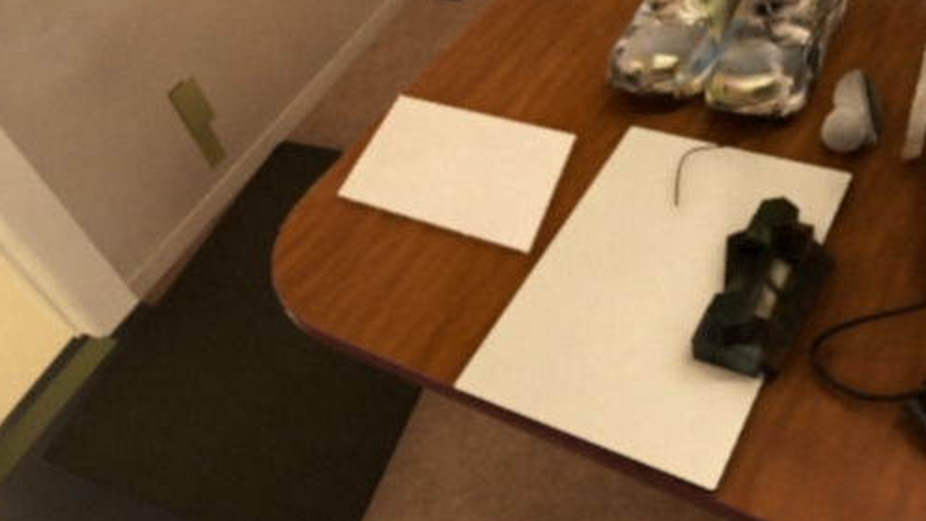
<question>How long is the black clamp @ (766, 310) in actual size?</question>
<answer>5 inches</answer>
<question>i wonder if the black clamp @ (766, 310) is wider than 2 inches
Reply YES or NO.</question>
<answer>YES</answer>
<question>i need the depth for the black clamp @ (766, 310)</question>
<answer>25 inches</answer>
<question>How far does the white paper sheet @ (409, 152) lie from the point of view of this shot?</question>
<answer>34 inches</answer>
